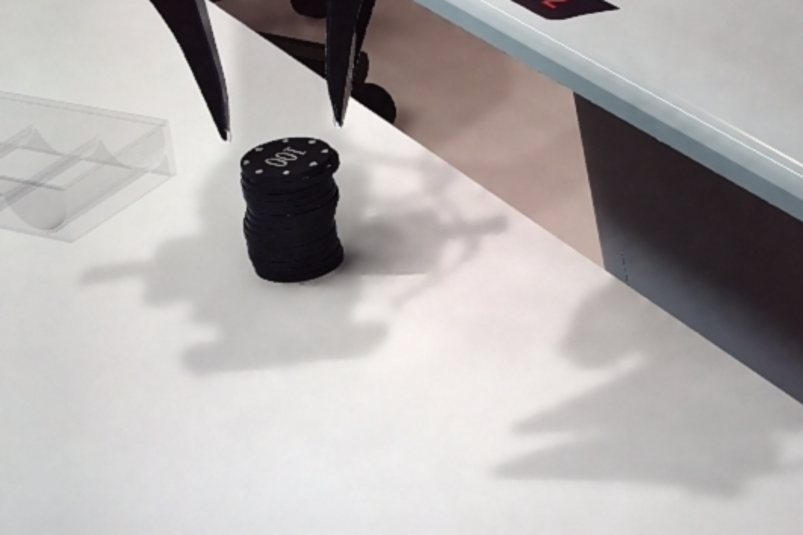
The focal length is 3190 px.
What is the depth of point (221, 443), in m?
1.220
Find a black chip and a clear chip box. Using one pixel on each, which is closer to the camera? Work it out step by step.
Black chip: pixel (277, 157), depth: about 132.9 cm
Clear chip box: pixel (59, 148), depth: about 148.5 cm
Depths: 132.9 < 148.5
Answer: black chip
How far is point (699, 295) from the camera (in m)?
1.802
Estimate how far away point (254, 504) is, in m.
1.175
